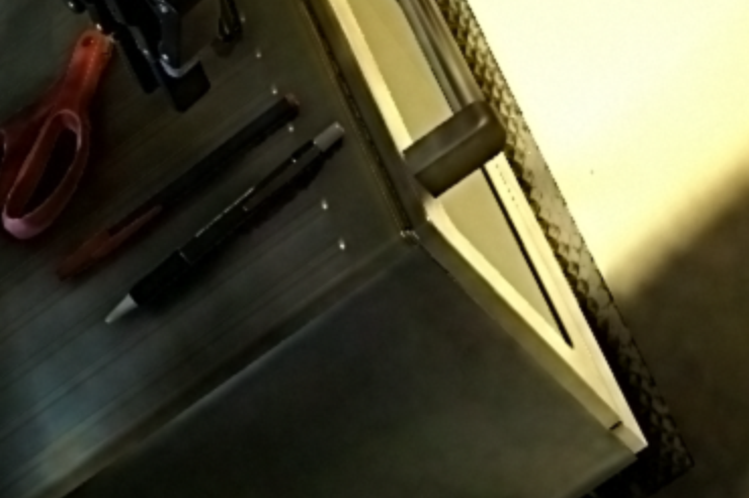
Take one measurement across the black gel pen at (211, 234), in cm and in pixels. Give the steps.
Actual size ≈ 14.6 cm
Opposite edges: (106, 321), (341, 127)
Size in the image = √((341 - 106)² + (321 - 127)²) = 305 px
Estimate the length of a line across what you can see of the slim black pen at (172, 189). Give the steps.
Actual size ≈ 14.6 cm
Opposite edges: (58, 277), (293, 97)
Size in the image = √((293 - 58)² + (277 - 97)²) = 296 px
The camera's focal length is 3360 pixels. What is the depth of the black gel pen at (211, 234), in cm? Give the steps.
Distance = focal length × actual size / size in the image = 3360 × 14.6 / 305 = 160.8 cm
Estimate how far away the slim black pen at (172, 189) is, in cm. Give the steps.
Distance = focal length × actual size / size in the image = 3360 × 14.6 / 296 = 165.7 cm
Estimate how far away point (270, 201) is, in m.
1.596
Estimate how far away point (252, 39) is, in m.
1.653
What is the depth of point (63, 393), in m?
1.613
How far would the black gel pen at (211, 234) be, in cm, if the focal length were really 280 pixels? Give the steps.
Distance = focal length × actual size / size in the image = 280 × 14.6 / 305 = 13.4 cm
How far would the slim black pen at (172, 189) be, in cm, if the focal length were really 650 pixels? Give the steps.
Distance = focal length × actual size / size in the image = 650 × 14.6 / 296 = 32.1 cm
